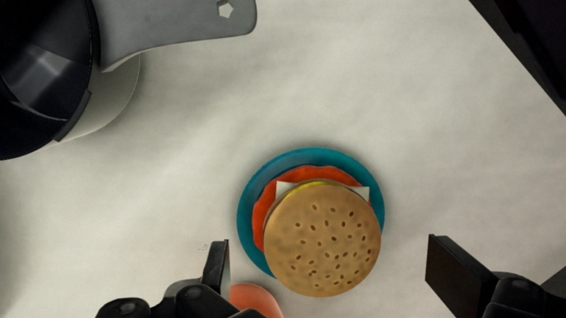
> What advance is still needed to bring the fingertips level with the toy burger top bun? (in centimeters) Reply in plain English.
The toy burger top bun: 2.9 cm.
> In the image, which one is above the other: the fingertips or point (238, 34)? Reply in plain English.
Point (238, 34) appears above the fingertips in the image.
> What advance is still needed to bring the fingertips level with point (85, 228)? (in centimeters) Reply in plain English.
Point (85, 228): 10.0 cm.
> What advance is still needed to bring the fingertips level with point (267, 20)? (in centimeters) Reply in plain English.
Point (267, 20): 10.2 cm.
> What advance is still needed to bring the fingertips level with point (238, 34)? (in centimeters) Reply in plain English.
Point (238, 34): 2.9 cm.
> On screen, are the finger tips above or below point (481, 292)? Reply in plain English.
The finger tips appear above point (481, 292) in the picture.
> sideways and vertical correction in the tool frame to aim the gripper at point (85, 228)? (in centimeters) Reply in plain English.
Move the gripper 15.3 cm to the left and 3.4 cm down.
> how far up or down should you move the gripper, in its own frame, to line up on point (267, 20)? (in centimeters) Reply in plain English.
The gripper's vertical error to point (267, 20), expressed in its own frame, is 10.6 cm up.
